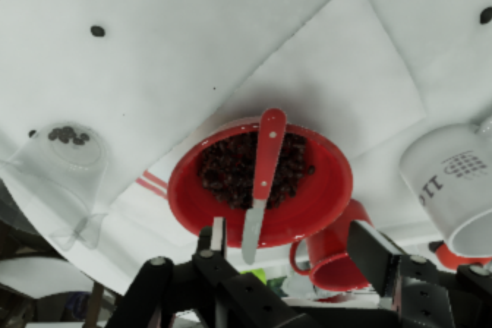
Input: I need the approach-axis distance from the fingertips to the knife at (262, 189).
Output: Along where the gripper points, the separation between its tips and the knife is 6.8 cm.
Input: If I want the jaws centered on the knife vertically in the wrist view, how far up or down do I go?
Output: Viewed through the wrist-mounted camera, the knife is displaced vertically from the gripper's boresight by 0.3 cm up.
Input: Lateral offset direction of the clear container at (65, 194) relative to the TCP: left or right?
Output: With respect to the fingers, the clear container is located on the left.
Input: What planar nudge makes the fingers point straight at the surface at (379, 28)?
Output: To center the surface at (379, 28) on the tool axis, the gripper moves 7.7 cm right and 12.4 cm up.
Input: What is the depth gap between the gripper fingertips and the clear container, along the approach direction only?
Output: In the pointing direction, the distance still to close between the jaws and the clear container is 11.6 cm.
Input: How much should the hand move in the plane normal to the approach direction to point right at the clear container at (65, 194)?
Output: In the gripper frame, pointing the fingers straight at the clear container at (65, 194) calls for a shift of 19.9 cm left and 1.9 cm down.
